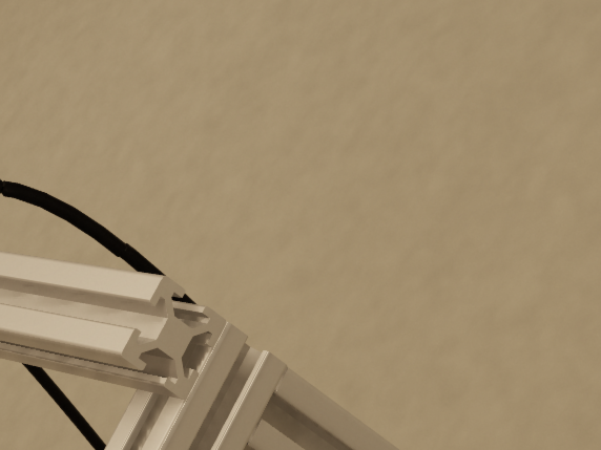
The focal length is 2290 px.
The estimated depth of the point at (121, 435) from the camera is 0.50 m.
From the viewpoint of this photo, the point at (172, 175) is 1.97 m away.
Judging by eye, the point at (140, 7) is 2.17 m from the camera.
The point at (573, 251) and the point at (311, 185) sit about 0.32 m from each other.
In camera coordinates, the point at (367, 280) has a depth of 1.70 m.
The point at (311, 185) has a depth from the camera of 1.82 m.
Comparing the point at (573, 251) and the point at (350, 146), the smaller distance from the camera belongs to the point at (573, 251).
